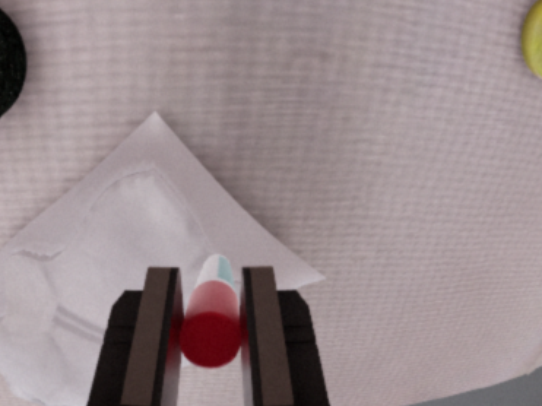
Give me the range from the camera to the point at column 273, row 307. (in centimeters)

8.4 centimeters.

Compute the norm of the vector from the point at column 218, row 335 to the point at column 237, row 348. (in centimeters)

0.5 centimeters.

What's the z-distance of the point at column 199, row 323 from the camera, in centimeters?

8.9 centimeters.

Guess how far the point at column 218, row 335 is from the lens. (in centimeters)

8.9 centimeters.

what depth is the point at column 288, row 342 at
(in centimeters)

8.2 centimeters.

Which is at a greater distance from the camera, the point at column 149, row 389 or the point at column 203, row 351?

The point at column 203, row 351.

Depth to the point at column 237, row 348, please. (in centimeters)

9.0 centimeters.

